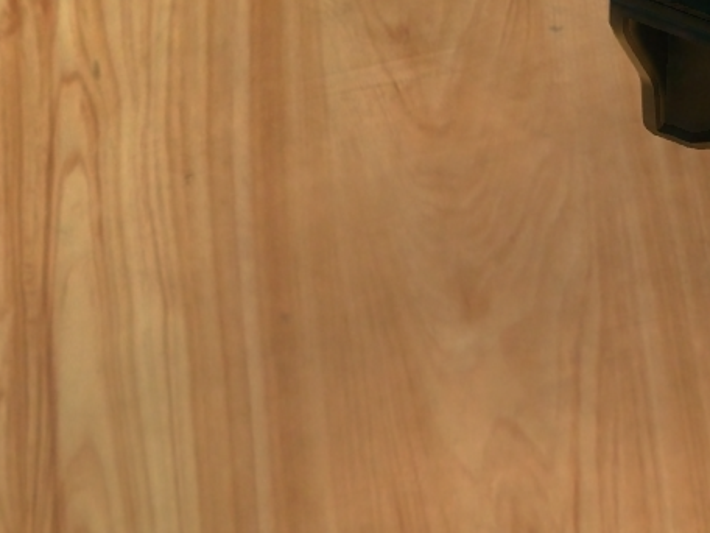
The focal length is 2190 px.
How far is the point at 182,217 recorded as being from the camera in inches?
21.27

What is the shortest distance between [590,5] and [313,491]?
0.454 feet

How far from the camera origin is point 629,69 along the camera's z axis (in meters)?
0.527

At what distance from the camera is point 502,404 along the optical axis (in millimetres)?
500

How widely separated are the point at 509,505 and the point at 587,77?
4.31 inches

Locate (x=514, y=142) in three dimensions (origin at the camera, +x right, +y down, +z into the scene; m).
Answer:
(0.038, -0.030, 0.527)

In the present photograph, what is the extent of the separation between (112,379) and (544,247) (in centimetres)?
10.8

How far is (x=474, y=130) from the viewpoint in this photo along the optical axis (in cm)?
53.1

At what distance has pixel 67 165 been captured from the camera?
554mm

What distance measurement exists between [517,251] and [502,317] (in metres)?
0.017

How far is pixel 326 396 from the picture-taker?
1.677 ft

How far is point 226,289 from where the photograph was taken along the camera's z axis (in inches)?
20.83

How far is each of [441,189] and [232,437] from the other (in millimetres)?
77

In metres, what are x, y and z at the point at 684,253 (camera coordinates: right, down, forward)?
(0.076, -0.003, 0.504)

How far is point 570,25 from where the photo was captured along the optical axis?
536mm

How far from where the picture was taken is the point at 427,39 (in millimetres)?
544

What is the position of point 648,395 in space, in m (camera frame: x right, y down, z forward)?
(0.066, 0.029, 0.492)

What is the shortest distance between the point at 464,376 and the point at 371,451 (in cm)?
2.8
